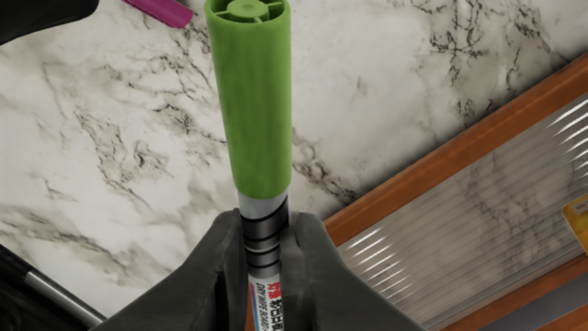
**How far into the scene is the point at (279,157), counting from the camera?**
Around 11.5 cm

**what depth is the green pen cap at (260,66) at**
Around 9.6 cm

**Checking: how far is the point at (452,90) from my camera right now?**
Around 41.4 cm

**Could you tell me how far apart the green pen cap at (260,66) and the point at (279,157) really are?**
Around 2.3 cm

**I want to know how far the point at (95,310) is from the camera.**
Around 51.5 cm

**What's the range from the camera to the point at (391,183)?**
Around 43.3 cm

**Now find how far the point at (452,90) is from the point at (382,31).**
Around 6.5 cm

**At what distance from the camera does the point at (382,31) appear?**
Around 37.9 cm

